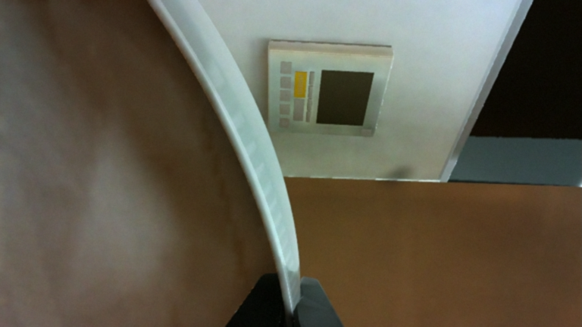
Operator: Who is nearer to the camera, the spot at (4,71) or the spot at (305,160)? Use a full sentence.
Robot: Comparing the spot at (4,71) with the spot at (305,160), the nearer to the camera is the spot at (4,71).
Operator: Which object, the spot at (345,131) or the spot at (184,258), has more distance to the camera? Use a full sentence.
Robot: From the camera's viewpoint, the farther of the spot at (345,131) and the spot at (184,258) is the spot at (345,131).
Operator: From the camera, how far is the spot at (461,271)? I need it in centimeters. Use a full sentence.
Robot: The estimated depth of the spot at (461,271) from the camera is 60 cm.
Operator: does the camera sit more than 30 cm from the spot at (278,41)
Robot: yes
Operator: depth of the spot at (552,211)
I need it in centimeters. Use a full sentence.
Robot: The estimated depth of the spot at (552,211) from the camera is 64 cm.
Operator: Measure the straight-line distance from the spot at (4,71) to the spot at (552,211). I need it in centimeters. Use a full sentence.
Robot: A string stretched from the spot at (4,71) to the spot at (552,211) would measure 66 cm.
Operator: Can you measure the spot at (184,258) to the spot at (305,160)? I need it in centimeters. Use a full sentence.
Robot: The estimated distance from the spot at (305,160) to the spot at (184,258) is 54 cm.
